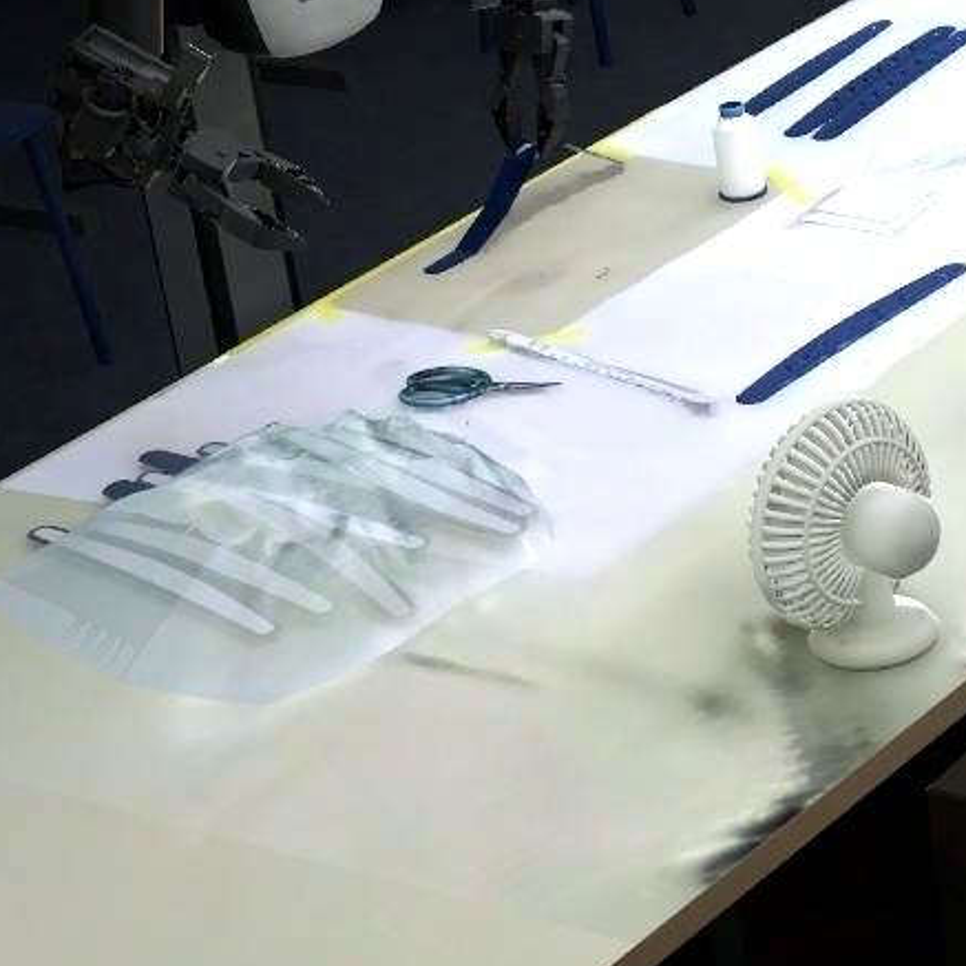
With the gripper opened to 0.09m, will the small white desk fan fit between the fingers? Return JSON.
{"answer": false}
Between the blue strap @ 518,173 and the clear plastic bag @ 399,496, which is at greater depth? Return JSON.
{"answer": "blue strap"}
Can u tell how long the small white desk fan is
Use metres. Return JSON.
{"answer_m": 0.24}
